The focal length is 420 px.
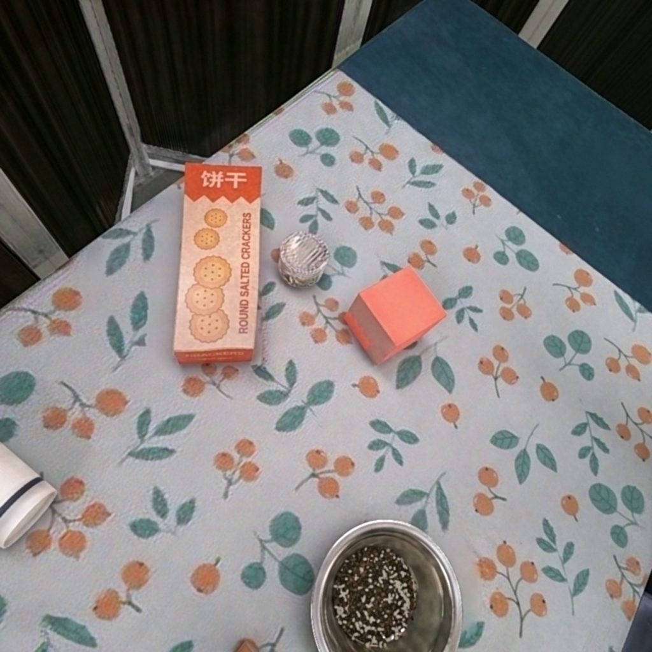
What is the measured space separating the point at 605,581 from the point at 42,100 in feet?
3.54

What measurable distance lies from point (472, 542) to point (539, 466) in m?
0.12

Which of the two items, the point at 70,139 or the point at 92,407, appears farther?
the point at 70,139

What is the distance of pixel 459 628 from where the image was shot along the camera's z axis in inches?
14.41

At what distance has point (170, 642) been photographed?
1.190ft

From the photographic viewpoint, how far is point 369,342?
469mm

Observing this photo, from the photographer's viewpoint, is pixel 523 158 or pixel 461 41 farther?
pixel 461 41

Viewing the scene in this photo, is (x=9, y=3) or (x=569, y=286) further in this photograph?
(x=9, y=3)

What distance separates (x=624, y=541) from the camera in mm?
467

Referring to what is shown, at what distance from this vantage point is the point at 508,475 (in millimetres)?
469

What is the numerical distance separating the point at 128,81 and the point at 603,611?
1349 millimetres

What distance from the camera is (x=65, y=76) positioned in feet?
2.69

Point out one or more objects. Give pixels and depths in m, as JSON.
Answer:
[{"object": "steel bowl", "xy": [436, 579], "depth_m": 0.388}, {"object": "orange block", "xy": [378, 325], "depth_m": 0.431}, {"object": "cracker box", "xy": [230, 275], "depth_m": 0.435}]

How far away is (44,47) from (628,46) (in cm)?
137.3

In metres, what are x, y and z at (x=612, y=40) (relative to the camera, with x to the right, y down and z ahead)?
(0.755, -0.752, 1.112)

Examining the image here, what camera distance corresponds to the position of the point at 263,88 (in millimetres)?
1033

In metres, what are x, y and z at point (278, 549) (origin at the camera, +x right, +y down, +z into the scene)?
(-0.045, 0.213, 0.401)

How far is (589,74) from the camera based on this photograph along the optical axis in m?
1.20
